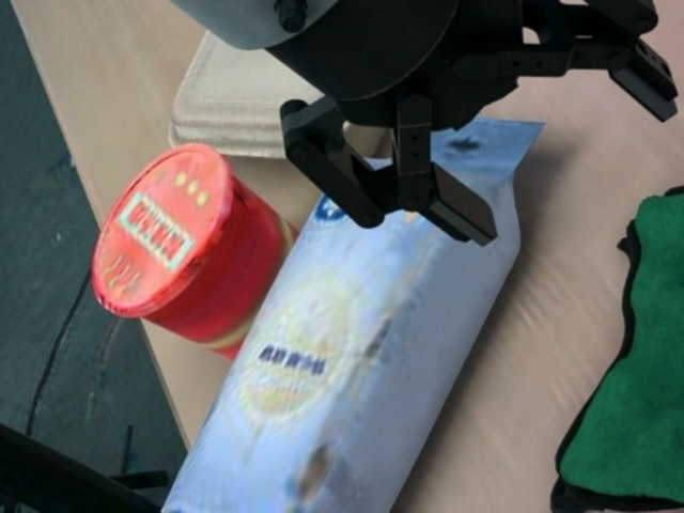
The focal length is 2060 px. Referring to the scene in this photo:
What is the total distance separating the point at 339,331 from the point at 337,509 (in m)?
0.09

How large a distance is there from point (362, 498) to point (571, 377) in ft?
0.40

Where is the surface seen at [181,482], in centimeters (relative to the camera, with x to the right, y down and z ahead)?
(-8.6, 12.1, 110.1)

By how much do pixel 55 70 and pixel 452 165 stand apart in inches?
21.79

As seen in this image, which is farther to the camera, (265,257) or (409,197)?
(265,257)

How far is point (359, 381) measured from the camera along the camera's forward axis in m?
1.03

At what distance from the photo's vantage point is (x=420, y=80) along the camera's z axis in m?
0.77

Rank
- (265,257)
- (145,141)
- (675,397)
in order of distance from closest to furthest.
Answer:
(675,397) → (265,257) → (145,141)

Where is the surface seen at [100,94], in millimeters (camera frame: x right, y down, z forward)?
(-177, -119, 1511)

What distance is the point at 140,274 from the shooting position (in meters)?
1.15

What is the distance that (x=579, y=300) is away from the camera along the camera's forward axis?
104.6cm

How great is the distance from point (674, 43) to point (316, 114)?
35.8 centimetres

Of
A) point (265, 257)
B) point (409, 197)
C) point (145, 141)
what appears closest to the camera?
point (409, 197)

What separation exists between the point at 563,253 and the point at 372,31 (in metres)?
0.38

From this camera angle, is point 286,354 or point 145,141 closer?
point 286,354

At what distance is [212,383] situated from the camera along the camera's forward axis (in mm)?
1237

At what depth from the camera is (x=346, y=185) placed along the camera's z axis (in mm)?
806

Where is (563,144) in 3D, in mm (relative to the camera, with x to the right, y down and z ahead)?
(120, -60, 1114)

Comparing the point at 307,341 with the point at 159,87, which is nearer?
the point at 307,341

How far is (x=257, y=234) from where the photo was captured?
1150 millimetres

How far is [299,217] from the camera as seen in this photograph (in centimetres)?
125.6

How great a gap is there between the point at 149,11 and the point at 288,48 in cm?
81.1

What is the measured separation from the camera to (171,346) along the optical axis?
1.29 m
